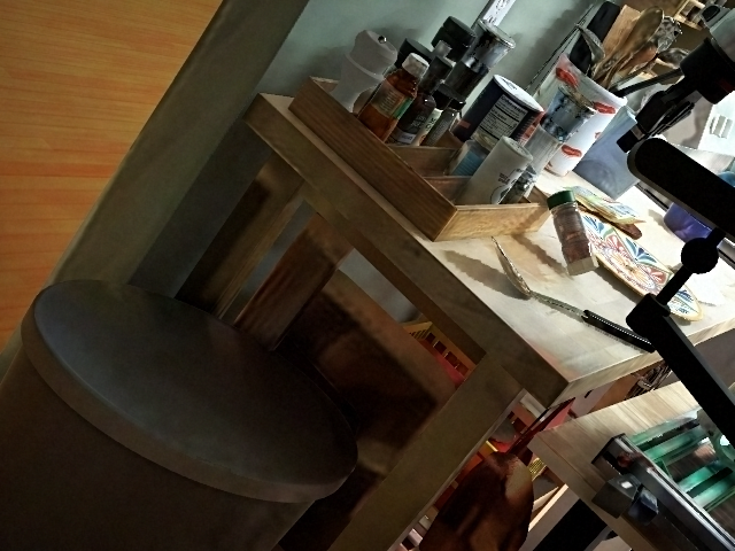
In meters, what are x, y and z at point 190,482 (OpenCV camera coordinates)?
(-0.204, 0.238, 1.351)

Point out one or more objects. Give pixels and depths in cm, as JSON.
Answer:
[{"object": "brown bottle", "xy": [395, 87], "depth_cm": 143.6}, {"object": "light grey grinder", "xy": [373, 56], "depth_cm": 144.9}, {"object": "container", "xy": [579, 240], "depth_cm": 163.2}, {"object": "white shaker canister", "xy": [488, 177], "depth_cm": 152.5}]

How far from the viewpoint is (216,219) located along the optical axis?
1643 mm

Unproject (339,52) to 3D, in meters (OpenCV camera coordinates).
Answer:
(-0.037, -0.297, 1.564)

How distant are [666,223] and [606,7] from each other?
50.2cm

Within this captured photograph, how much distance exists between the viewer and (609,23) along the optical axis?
200.4 centimetres

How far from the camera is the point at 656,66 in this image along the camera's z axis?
8.082 ft

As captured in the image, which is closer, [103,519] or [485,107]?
[103,519]

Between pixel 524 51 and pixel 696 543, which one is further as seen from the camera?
pixel 524 51

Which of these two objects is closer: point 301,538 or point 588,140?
point 301,538

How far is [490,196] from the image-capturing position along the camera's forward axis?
1533 mm

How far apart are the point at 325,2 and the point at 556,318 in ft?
1.595

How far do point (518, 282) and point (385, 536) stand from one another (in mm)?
368

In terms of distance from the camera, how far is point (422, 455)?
1.465 meters

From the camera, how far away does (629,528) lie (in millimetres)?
1271

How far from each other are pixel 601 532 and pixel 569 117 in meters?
0.562

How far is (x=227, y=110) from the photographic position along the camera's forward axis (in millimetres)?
1494

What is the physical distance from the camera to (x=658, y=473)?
4.279ft
